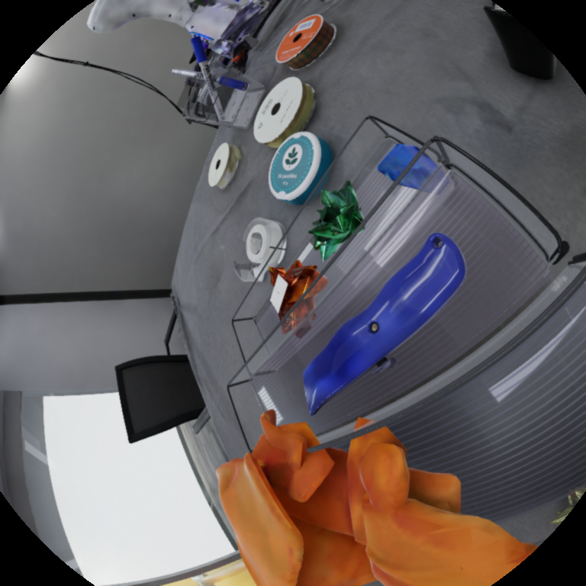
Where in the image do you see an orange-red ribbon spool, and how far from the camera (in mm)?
(304, 46), 195 mm

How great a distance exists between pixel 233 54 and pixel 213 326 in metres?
0.63

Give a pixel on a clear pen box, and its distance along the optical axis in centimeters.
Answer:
[236,114], 30.0 centimeters

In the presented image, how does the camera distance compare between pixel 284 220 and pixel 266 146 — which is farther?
pixel 266 146

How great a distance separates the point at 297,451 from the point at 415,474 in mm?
49

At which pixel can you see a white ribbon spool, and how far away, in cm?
(290, 97), 22.2 cm

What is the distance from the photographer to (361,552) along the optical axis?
0.212 ft

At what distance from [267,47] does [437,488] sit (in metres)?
0.63

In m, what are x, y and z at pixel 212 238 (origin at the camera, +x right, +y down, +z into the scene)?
(-0.146, -0.099, 0.418)

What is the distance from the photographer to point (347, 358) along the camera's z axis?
0.426 ft

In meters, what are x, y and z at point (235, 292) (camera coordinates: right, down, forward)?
(-0.083, -0.001, 0.346)

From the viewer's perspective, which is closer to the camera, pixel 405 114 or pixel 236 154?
pixel 405 114

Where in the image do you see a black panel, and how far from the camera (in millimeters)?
(156,384), 1050 millimeters

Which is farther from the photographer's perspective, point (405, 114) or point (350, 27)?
point (350, 27)

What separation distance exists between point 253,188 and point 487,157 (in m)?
0.28

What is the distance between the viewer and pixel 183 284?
55.8cm

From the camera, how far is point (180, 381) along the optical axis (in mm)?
1125

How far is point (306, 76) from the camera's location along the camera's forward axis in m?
0.23

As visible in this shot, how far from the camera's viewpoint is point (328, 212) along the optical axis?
0.605 ft

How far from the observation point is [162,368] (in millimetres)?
1130

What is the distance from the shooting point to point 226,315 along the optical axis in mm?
370
